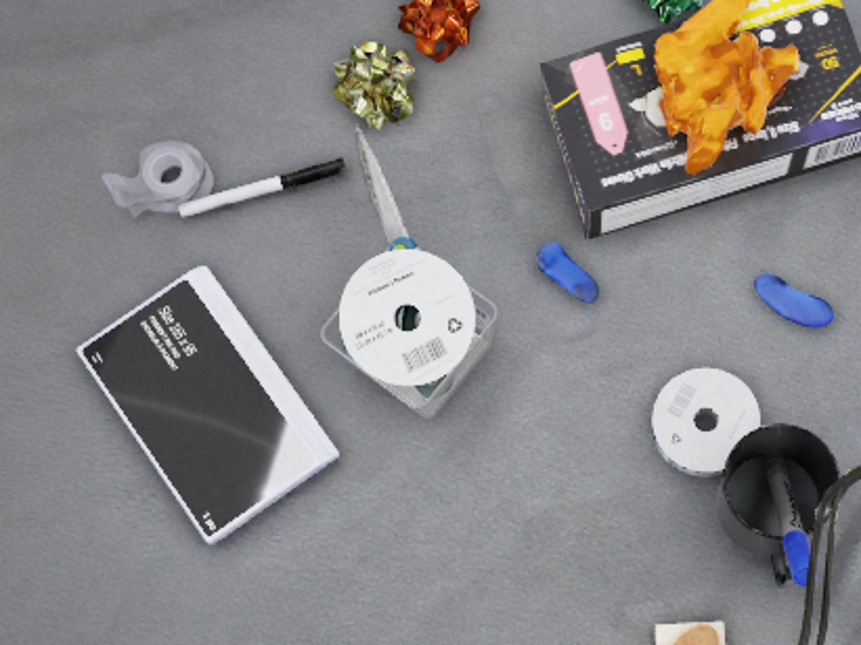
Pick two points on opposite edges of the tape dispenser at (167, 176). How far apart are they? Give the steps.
Real size ≈ 7.7 cm
Edges: (118, 205), (202, 157)
Size in the image = sqrt((202 - 118)^2 + (205 - 157)^2) = 97 px
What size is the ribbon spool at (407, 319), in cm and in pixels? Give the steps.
Real size ≈ 9.9 cm
Edges: (407, 249), (407, 385)
Size in the image = 385 - 249 = 136 px
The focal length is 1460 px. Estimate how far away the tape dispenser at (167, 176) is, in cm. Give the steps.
Distance = focal length * real size / size in the image = 1460 * 7.7 / 97 = 115.9 cm
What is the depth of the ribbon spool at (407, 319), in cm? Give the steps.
Distance = focal length * real size / size in the image = 1460 * 9.9 / 136 = 106.3 cm
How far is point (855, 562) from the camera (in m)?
1.10
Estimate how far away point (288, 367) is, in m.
1.16
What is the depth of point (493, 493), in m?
1.13
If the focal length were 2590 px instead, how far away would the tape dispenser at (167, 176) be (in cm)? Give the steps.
Distance = focal length * real size / size in the image = 2590 * 7.7 / 97 = 205.6 cm
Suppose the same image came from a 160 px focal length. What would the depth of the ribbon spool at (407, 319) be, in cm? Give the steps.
Distance = focal length * real size / size in the image = 160 * 9.9 / 136 = 11.6 cm
